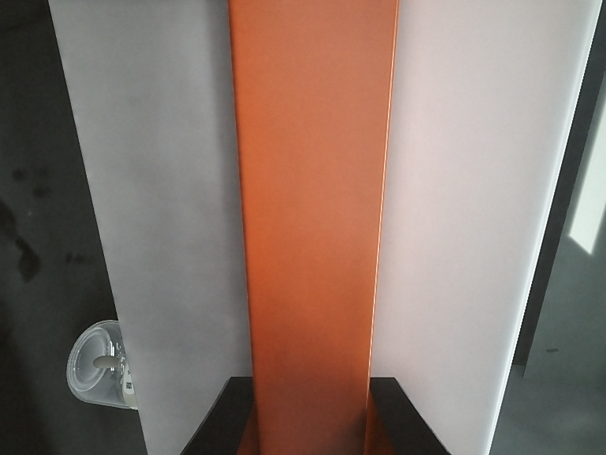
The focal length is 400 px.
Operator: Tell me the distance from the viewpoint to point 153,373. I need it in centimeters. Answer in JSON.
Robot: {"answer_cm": 11.2}
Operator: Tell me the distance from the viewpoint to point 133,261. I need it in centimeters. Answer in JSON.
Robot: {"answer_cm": 9.8}
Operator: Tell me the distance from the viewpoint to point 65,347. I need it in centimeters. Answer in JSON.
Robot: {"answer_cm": 37.8}
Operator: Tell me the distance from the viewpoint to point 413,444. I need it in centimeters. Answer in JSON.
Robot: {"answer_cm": 6.1}
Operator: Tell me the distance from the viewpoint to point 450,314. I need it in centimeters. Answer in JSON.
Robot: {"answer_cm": 8.8}
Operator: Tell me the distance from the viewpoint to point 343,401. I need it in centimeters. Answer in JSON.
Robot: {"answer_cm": 7.1}
